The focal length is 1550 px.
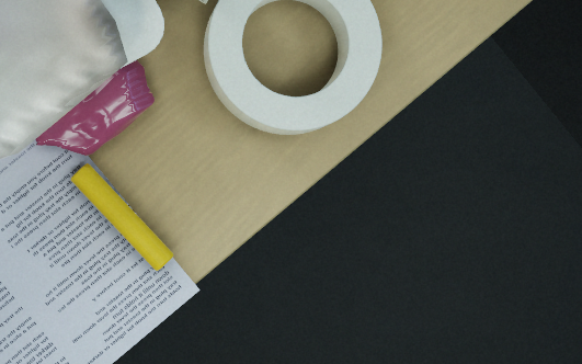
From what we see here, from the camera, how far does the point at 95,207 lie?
118.1 cm

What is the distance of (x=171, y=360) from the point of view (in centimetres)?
192.8

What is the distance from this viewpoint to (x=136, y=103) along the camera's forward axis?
3.838 ft

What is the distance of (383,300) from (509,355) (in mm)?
178

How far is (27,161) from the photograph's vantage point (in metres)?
1.18

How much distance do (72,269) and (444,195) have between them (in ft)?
2.89

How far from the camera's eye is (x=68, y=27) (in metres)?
1.07

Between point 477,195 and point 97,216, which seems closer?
point 97,216

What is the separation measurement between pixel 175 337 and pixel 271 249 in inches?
6.39

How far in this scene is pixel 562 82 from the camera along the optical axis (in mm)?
2001

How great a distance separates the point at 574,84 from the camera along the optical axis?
6.572 ft

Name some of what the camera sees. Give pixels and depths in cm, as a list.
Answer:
- yellow marker (94,194): 116.3 cm

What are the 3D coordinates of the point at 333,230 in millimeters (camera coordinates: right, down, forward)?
(54, 62, 1959)

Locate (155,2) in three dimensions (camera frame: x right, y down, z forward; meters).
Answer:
(-0.100, -0.132, 1.135)

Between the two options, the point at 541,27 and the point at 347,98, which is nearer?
the point at 347,98

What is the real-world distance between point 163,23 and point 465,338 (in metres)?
0.95

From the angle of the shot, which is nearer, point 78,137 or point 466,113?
point 78,137

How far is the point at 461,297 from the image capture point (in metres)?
1.98
